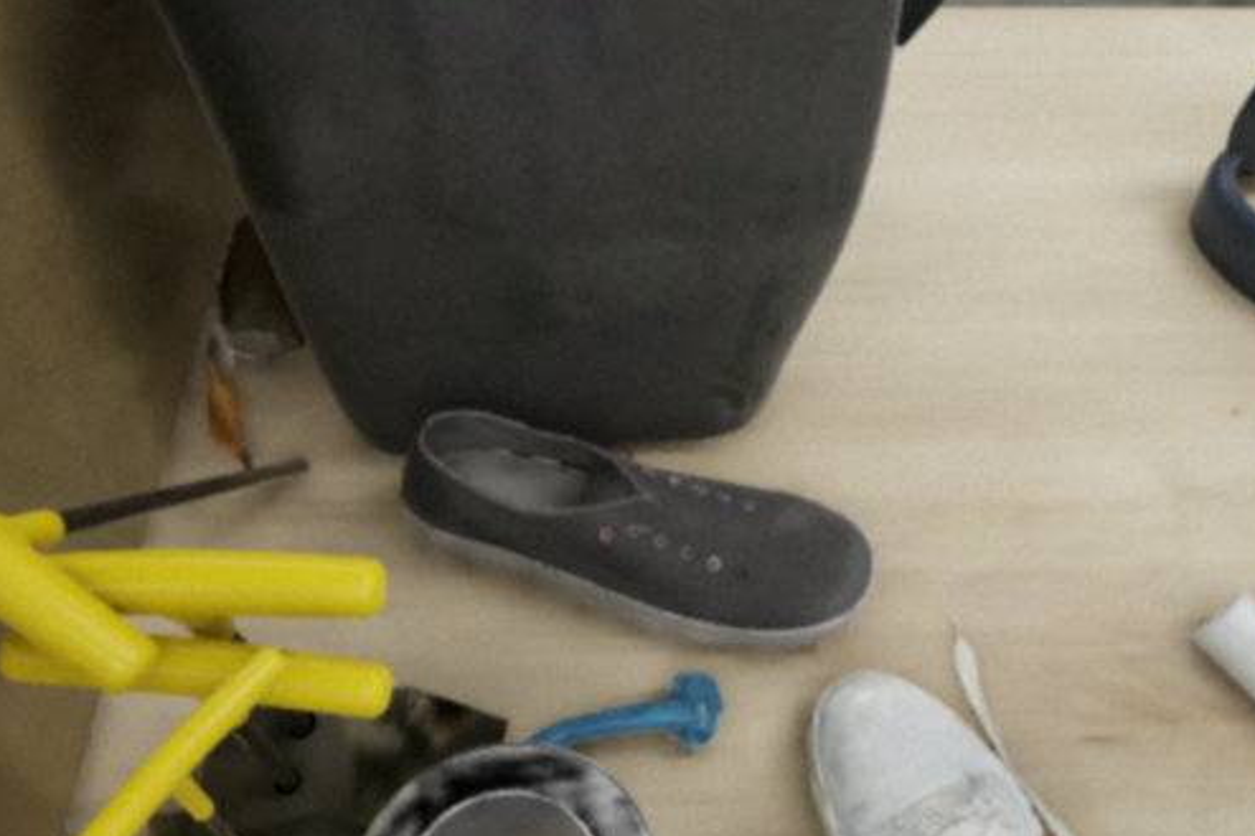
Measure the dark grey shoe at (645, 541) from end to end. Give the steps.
Real size: about 23.9 cm
Endpoints: (401, 477), (865, 599)
Apparent size = sqrt((865 - 401)^2 + (599 - 477)^2) = 480 px
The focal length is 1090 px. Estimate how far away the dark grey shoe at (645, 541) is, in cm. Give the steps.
Distance = focal length * real size / apparent size = 1090 * 23.9 / 480 = 54.3 cm
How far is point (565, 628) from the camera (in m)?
0.561
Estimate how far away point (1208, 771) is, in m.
0.525
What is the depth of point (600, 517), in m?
0.524
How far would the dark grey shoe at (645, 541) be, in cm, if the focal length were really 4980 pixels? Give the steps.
Distance = focal length * real size / apparent size = 4980 * 23.9 / 480 = 248.0 cm
